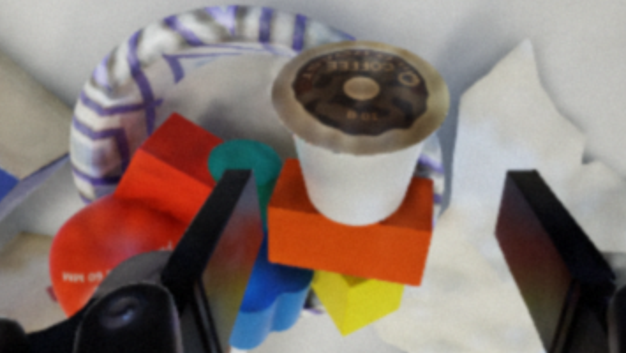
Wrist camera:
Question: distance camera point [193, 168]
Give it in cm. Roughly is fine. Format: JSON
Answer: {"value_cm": 15}

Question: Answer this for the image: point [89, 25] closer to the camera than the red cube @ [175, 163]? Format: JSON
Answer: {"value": false}

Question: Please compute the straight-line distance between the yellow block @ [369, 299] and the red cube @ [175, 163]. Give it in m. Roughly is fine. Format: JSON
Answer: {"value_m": 0.09}

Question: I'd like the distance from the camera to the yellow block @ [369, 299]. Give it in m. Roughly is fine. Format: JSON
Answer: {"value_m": 0.15}

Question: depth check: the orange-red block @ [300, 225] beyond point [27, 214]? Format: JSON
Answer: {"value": false}

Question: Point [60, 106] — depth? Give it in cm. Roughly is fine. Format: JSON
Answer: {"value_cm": 19}

